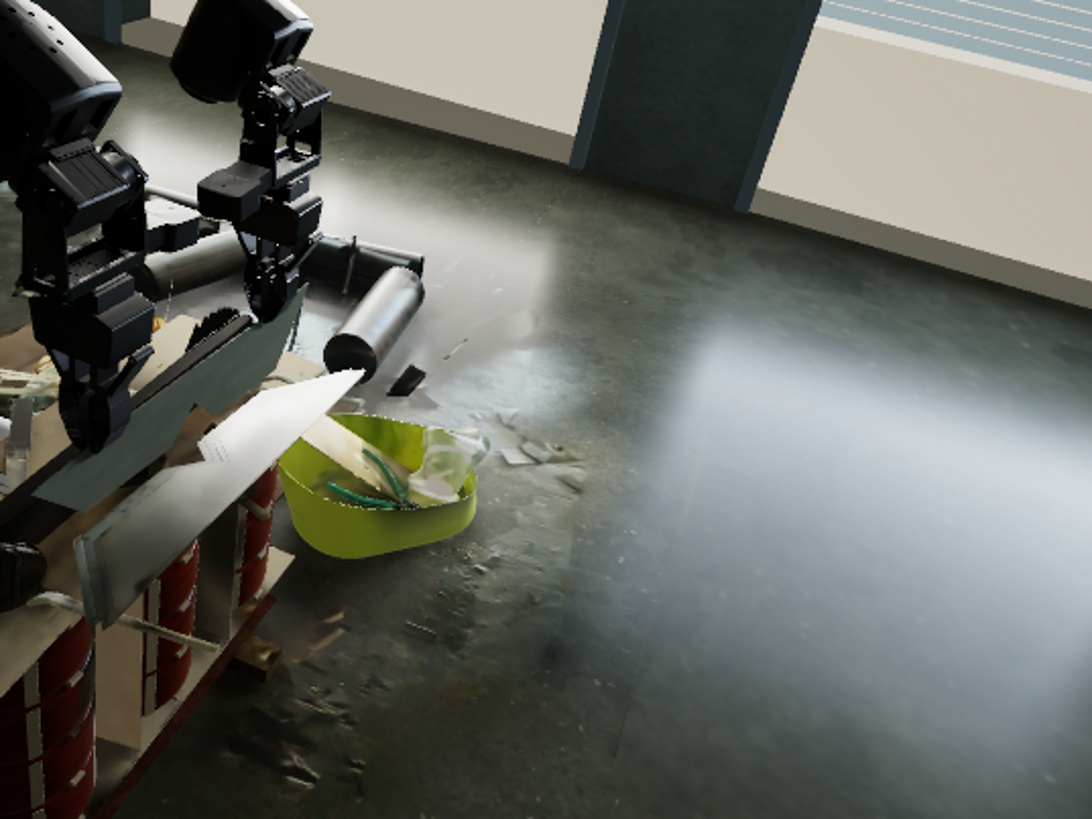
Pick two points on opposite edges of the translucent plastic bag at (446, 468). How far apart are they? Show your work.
Actual size ≈ 12.2 cm
Endpoints: (437, 495), (460, 428)
Apparent size = √((460 - 437)² + (495 - 428)²) = 71 px
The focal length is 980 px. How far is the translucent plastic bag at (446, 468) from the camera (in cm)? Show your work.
Depth = focal length · actual size / apparent size = 980 · 12.2 / 71 = 168.4 cm
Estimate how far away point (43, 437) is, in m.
1.099
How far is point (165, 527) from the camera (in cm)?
93.7
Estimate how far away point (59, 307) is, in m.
0.774
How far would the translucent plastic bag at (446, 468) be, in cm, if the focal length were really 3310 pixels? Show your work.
Depth = focal length · actual size / apparent size = 3310 · 12.2 / 71 = 568.8 cm
